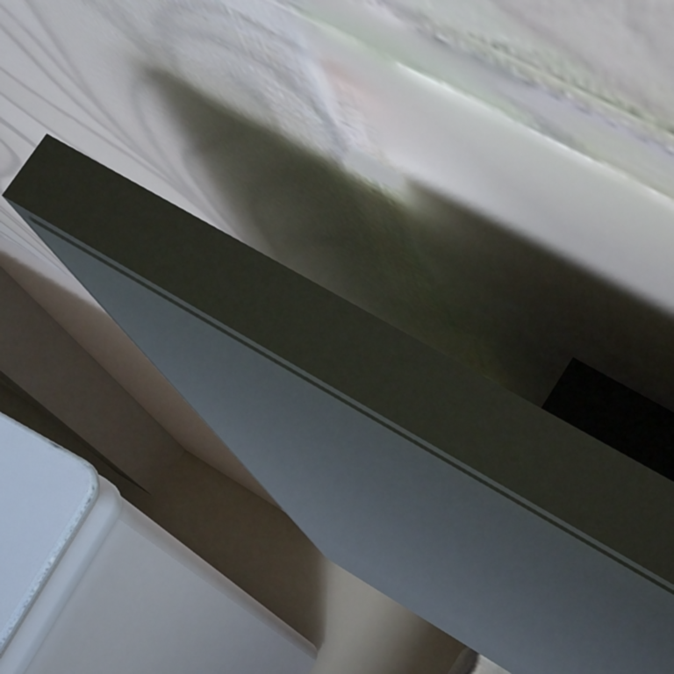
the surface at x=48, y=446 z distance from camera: 38.0 inches.
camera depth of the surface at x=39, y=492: 37.6 inches.
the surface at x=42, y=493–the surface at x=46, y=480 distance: 0.3 inches.
